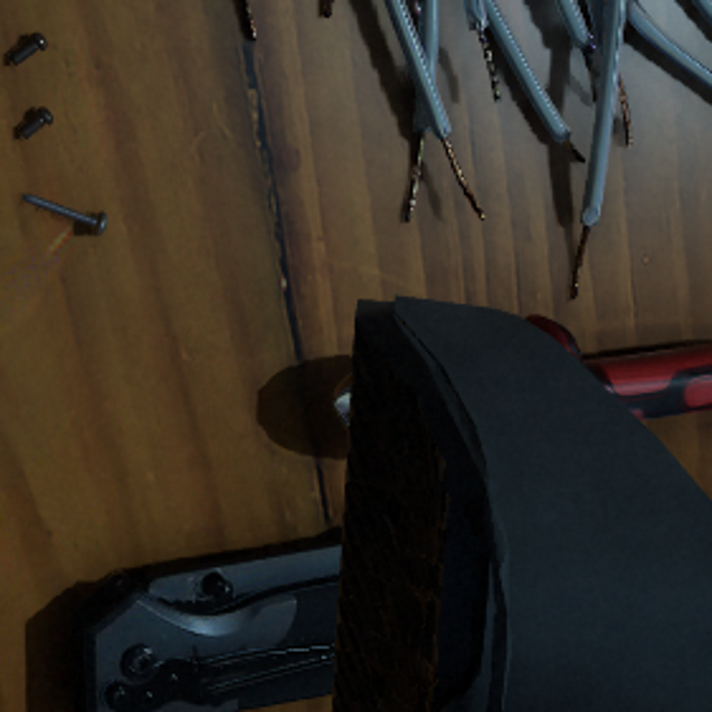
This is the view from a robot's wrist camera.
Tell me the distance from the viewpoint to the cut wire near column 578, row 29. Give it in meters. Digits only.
0.359
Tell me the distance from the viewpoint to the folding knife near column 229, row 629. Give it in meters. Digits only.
0.345
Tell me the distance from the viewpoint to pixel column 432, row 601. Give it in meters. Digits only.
0.097
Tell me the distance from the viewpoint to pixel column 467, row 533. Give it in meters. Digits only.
0.088
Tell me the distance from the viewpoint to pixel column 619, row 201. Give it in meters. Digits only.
0.384
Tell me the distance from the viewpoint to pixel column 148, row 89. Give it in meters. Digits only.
0.323
